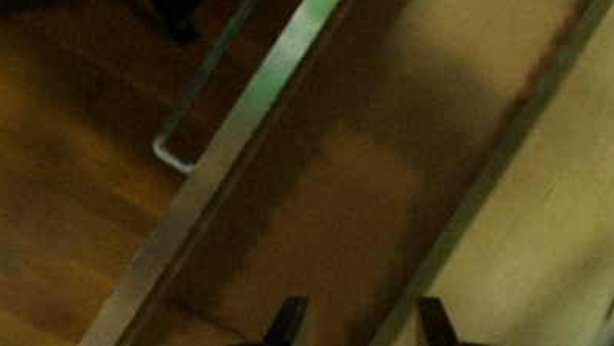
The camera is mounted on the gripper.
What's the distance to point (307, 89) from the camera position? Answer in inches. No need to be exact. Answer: The camera is 18 in from point (307, 89).
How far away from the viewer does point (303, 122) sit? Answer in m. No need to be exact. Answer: I'd estimate 0.46 m.
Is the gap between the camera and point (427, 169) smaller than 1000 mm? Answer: Yes.
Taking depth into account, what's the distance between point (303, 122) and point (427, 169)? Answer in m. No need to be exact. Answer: They're about 0.13 m apart.
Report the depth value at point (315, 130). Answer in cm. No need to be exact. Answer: It's roughly 46 cm from the lens.
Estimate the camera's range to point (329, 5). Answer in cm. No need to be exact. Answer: Close to 28 cm.
